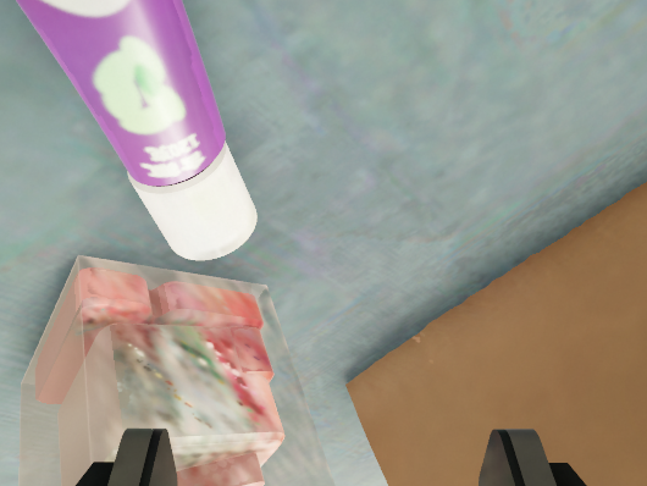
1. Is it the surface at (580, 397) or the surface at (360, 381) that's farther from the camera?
The surface at (360, 381)
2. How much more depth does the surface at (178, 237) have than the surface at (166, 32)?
1.6 in
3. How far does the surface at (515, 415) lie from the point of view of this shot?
12.0 in
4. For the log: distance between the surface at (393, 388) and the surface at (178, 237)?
7.2 in
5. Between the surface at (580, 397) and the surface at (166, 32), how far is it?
9.5 in
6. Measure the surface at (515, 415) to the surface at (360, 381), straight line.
3.4 in
